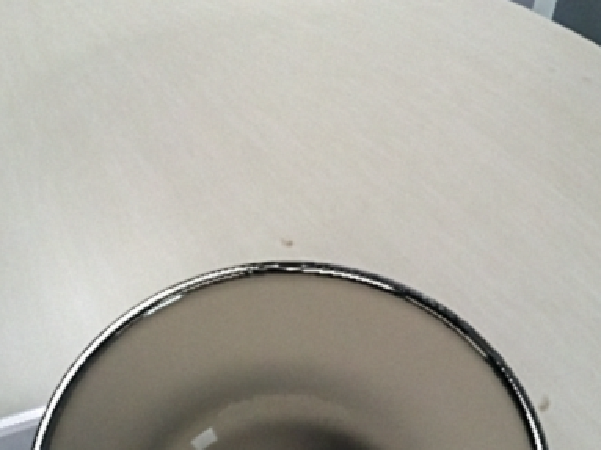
> Camera-to-pixel <361, 104> range? Give it in centimeters. A rough figure will do.
26
> the depth at pixel <222, 417>? Give it in centimeters. A rough figure will do.
11
> Give me the depth of pixel <49, 295>. Give it in centimeters. A rough figure will do.
16
